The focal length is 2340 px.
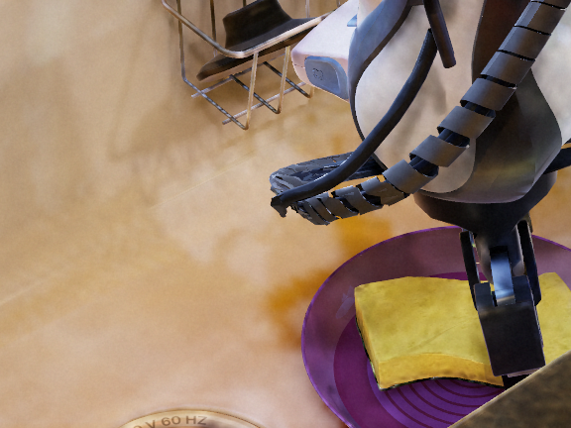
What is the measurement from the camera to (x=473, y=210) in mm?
1141

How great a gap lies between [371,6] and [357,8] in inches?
3.53

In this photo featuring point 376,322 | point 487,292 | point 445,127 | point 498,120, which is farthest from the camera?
point 376,322

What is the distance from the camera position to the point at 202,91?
131.1cm

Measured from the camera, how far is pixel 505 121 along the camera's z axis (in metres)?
0.94

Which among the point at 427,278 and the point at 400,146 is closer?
the point at 400,146

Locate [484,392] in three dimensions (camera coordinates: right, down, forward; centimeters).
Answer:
(10.6, 9.6, 125.0)

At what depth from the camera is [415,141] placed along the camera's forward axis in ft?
3.14

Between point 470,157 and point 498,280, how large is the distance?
208 millimetres

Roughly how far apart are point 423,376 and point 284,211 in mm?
346

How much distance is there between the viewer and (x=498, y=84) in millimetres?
870

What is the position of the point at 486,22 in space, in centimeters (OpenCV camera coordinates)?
(7.8, -7.5, 90.7)

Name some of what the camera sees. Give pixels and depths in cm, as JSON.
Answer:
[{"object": "wire sponge holder", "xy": [278, 38], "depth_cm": 125.0}]

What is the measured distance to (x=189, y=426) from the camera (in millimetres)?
1241

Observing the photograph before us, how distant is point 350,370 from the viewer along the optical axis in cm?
126.6

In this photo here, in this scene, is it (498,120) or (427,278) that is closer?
(498,120)

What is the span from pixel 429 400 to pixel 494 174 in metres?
0.31

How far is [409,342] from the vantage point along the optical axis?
1225 mm
